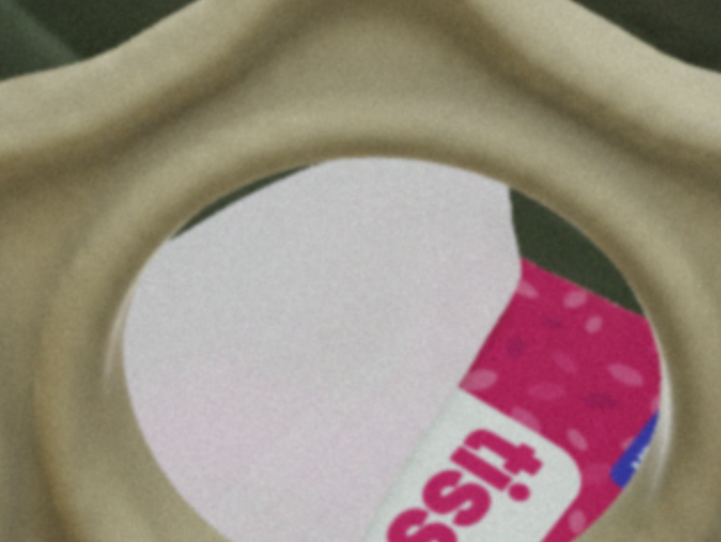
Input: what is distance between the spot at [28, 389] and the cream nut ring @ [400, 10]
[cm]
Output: 2.9 cm.
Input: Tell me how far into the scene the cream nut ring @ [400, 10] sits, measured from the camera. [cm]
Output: 8.2 cm.
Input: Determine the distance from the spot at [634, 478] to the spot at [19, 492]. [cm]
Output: 3.5 cm.
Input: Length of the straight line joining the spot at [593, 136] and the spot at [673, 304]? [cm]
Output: 0.9 cm.
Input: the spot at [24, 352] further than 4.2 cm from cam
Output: Yes.
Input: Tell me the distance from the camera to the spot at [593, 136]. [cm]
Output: 8.4 cm.
